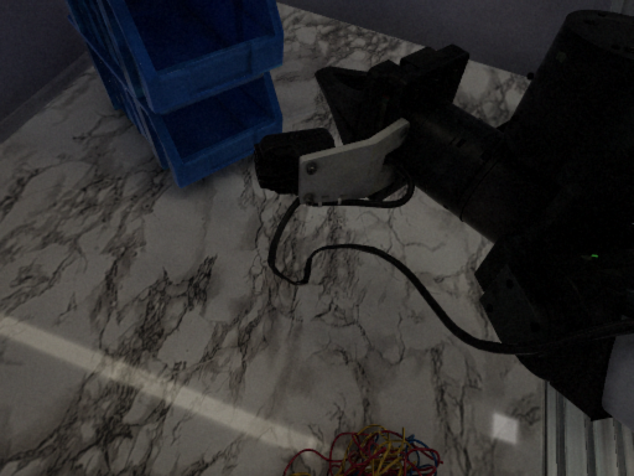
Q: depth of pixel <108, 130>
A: 541mm
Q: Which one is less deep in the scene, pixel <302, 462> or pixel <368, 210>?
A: Pixel <302, 462>
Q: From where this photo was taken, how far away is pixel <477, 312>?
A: 457mm
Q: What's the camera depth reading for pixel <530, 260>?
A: 188mm
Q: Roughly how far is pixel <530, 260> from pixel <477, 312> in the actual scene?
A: 291mm
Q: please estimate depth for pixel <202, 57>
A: 373mm
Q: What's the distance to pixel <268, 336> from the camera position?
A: 413mm
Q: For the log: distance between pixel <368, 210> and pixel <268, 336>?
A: 211mm
